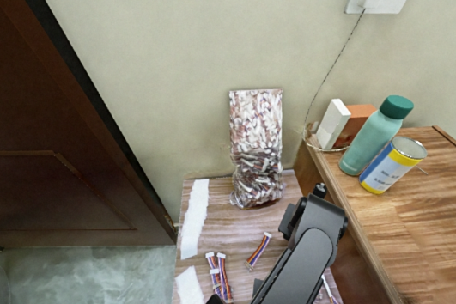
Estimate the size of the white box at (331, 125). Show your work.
Real size: about 13.1 cm
Opposite edges: (321, 146), (343, 104)
Size in pixels = sqrt((343 - 321)^2 + (146 - 104)^2) = 47 px
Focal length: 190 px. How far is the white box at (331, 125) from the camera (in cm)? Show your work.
Distance = focal length * real size / size in pixels = 190 * 13.1 / 47 = 53.0 cm
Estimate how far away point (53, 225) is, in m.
0.830
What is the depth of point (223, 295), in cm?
44.7
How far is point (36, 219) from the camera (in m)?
0.778
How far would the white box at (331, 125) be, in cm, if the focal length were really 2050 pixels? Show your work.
Distance = focal length * real size / size in pixels = 2050 * 13.1 / 47 = 571.4 cm
